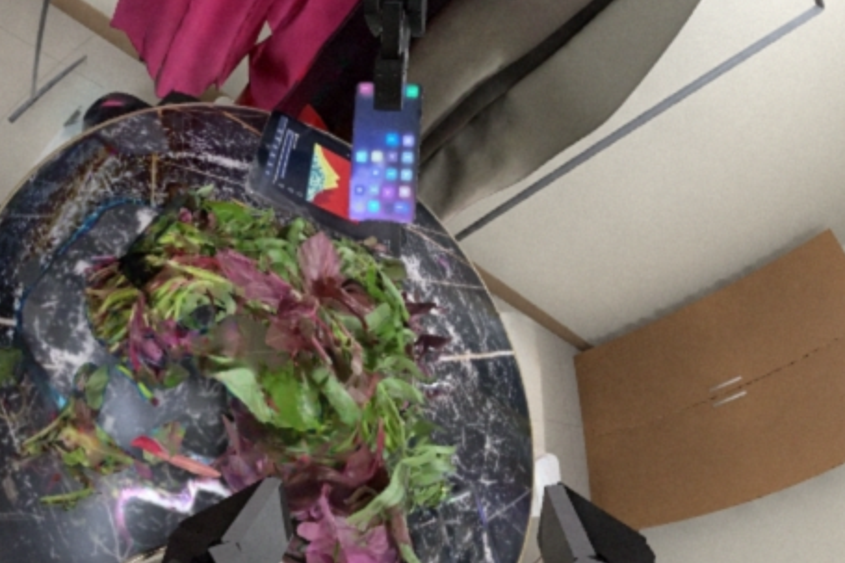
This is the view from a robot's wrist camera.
- hand lateral shift for the purple salad leaves at 270,287 (centimetres; use signs: + is right): -15
- wrist image vertical delta from the tool axis to the purple salad leaves at 270,287 (centimetres; count down as positive): -5
- gap fingertips the phone at 385,138 (centimetres): 32
